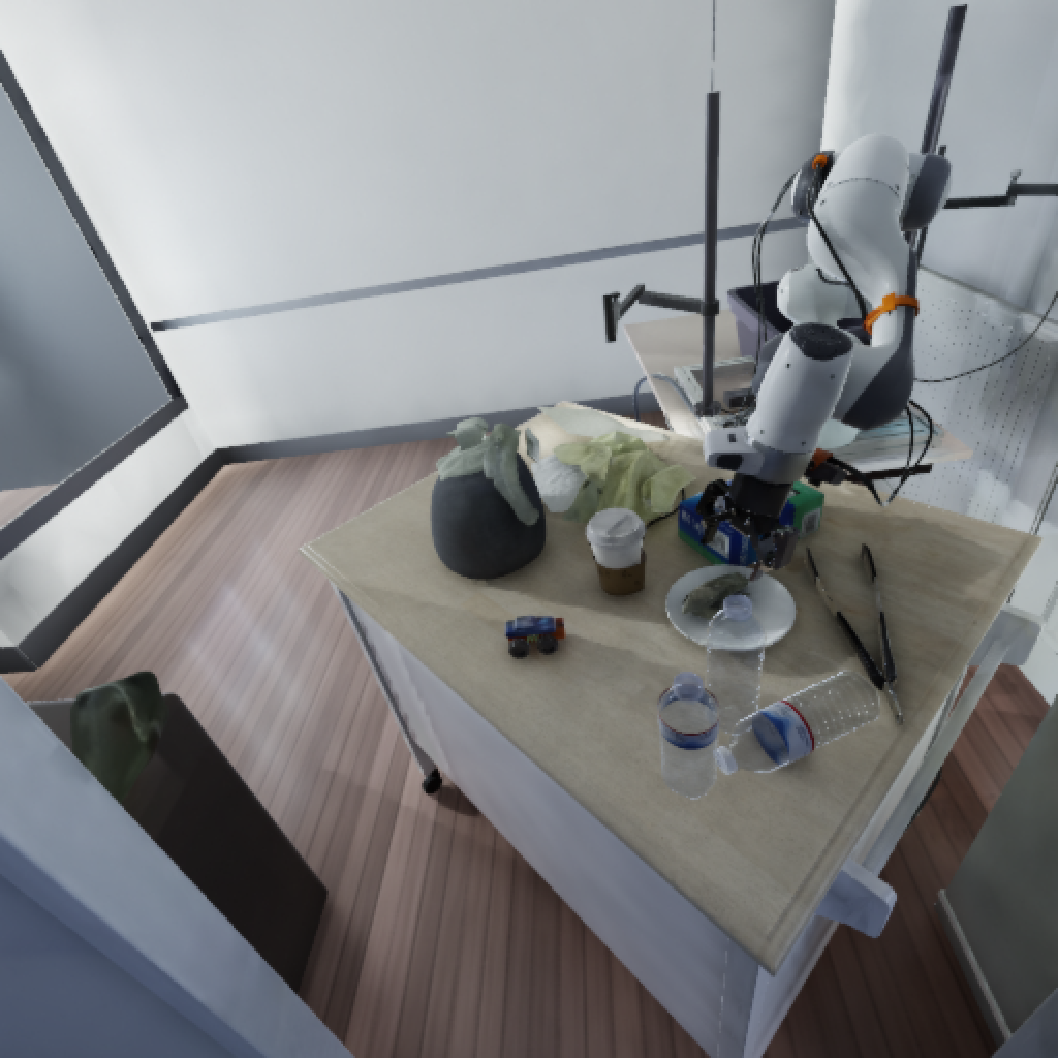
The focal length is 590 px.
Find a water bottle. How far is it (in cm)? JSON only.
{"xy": [682, 757], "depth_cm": 62.7}
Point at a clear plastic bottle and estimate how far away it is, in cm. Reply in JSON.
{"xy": [829, 707], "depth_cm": 67.6}
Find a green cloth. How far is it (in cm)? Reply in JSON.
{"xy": [641, 492], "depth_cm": 111.7}
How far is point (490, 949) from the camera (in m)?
1.40
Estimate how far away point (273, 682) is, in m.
2.21
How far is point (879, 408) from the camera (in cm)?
71.6
